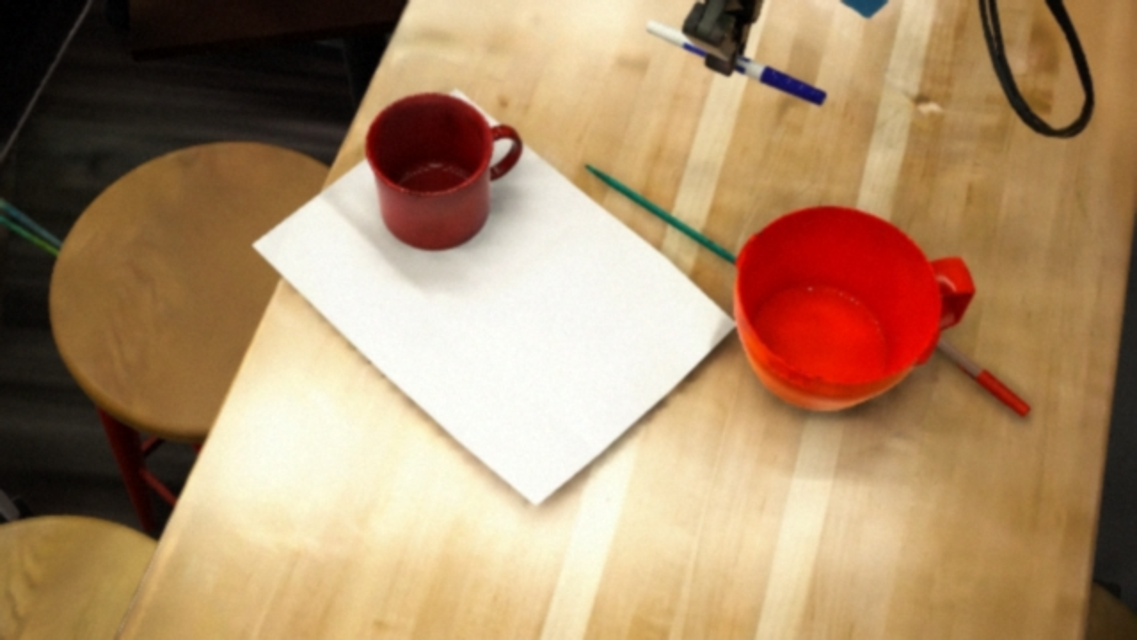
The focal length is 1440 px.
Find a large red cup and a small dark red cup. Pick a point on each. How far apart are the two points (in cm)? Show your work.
Large red cup: pixel (880, 306), depth ~ 102.6 cm
Small dark red cup: pixel (430, 185), depth ~ 107.6 cm
Offset in the image plane ~ 33.7 cm
Depth offset = 107.6 - 102.6 = 5.0 cm
Distance = sqrt(offset in the image plane**2 + depth offset**2) = sqrt(33.7**2 + 5.0**2) = 34.1 cm
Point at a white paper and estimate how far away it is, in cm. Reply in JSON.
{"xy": [535, 360], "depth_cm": 101.0}
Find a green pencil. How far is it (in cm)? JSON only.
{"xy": [674, 223], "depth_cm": 106.6}
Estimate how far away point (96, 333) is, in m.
1.37
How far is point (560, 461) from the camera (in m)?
0.96
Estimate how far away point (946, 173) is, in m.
1.10
